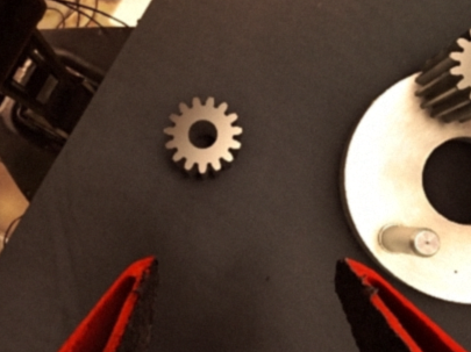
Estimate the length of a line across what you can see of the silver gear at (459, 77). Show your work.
True size ≈ 4.2 cm
Edge pixels: (459, 37), (459, 120)
Size in pixels = 120 - 37 = 83 px
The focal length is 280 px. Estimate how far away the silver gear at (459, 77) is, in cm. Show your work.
Depth = focal length · true size / size in pixels = 280 · 4.2 / 83 = 14.2 cm
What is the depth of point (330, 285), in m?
0.164
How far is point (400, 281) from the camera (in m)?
0.161
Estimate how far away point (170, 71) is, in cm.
17.7
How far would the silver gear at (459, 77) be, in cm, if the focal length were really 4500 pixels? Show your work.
Depth = focal length · true size / size in pixels = 4500 · 4.2 / 83 = 227.7 cm
